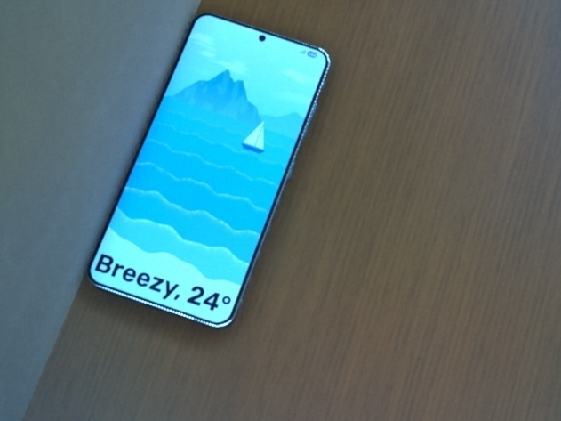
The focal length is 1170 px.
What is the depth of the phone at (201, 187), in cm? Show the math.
True span ≈ 14.7 cm
Opposite edges: (155, 309), (261, 29)
Apparent span = √((261 - 155)² + (309 - 29)²) = 299 px
Distance from the camera = focal length · true span / apparent span = 1170 · 14.7 / 299 = 57.5 cm
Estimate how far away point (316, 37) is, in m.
0.580
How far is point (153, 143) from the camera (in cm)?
54.7
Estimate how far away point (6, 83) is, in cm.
35.2
